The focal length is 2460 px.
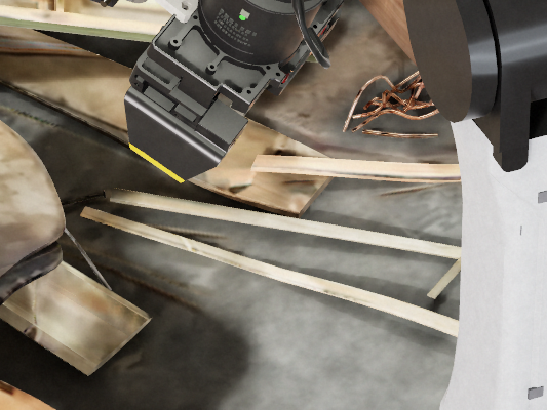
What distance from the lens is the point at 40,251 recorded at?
1.23m

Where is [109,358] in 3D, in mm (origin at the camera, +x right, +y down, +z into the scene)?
(-85, 79, 1271)

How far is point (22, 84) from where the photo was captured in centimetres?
138.4

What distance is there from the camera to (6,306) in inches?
49.30

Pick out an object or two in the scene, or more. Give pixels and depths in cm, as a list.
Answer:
- bamboo strip [397, 308]: 128.7 cm

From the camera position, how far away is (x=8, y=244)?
4.021 ft

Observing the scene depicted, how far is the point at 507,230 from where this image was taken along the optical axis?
0.95 m

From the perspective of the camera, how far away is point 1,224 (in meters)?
1.24

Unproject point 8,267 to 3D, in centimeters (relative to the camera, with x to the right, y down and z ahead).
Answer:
(-13.1, 3.1, 121.4)

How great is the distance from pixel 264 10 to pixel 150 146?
112 mm

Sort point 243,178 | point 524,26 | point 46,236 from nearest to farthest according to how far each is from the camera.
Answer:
point 524,26 → point 46,236 → point 243,178

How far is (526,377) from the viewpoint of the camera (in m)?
1.00

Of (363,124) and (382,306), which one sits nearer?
(382,306)

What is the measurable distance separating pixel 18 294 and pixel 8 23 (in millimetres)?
177

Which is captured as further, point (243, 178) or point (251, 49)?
point (243, 178)

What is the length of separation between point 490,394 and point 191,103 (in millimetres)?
301

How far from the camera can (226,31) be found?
4.072ft

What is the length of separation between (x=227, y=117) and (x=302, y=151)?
103 millimetres
